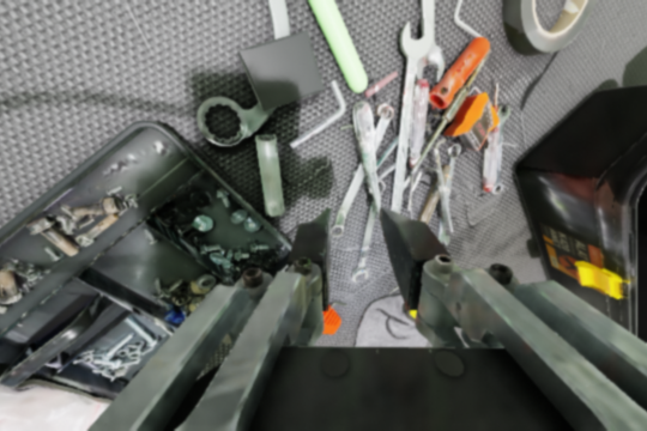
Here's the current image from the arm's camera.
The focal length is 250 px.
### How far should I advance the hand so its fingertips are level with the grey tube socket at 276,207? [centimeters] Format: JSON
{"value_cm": 8.8}

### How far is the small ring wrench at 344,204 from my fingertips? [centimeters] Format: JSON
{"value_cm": 12.9}

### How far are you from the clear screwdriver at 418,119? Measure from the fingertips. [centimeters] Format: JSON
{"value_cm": 16.2}

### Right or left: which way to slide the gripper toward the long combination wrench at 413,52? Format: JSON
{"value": "right"}

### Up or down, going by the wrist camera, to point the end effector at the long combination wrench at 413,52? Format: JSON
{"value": "up"}

